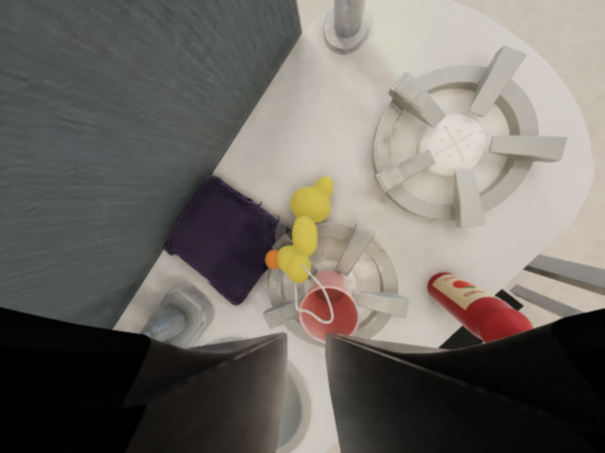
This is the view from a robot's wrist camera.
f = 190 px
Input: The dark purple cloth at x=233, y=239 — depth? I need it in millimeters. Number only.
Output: 205
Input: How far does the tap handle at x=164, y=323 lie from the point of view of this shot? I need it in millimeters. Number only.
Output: 192
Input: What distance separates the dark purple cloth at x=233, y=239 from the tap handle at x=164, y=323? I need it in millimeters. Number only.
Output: 105
